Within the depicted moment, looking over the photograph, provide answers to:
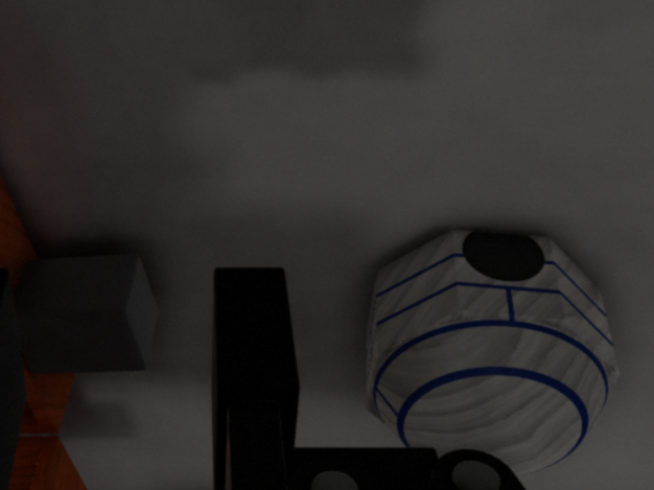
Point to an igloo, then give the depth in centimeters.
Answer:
(486, 305), 15.1 centimeters

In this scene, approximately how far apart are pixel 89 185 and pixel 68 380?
0.146 feet

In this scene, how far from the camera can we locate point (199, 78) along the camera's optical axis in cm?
14.5

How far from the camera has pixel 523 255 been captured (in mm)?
160

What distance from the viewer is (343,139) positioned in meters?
0.152

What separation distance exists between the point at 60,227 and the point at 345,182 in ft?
0.171

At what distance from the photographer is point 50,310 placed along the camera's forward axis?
15.5 cm

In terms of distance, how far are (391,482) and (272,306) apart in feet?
0.065

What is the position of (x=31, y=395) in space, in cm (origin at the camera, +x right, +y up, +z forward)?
(-5.4, -2.8, 16.8)

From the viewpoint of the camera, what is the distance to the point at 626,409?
0.195 m

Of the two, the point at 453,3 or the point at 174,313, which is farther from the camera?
the point at 174,313

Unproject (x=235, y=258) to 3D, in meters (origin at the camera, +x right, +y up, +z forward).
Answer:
(-0.017, -0.002, 0.171)

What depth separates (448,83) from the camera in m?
0.145

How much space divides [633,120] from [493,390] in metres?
0.045

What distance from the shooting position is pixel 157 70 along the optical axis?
0.472 feet

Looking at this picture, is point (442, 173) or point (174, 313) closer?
point (442, 173)

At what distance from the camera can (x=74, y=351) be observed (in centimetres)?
16.0
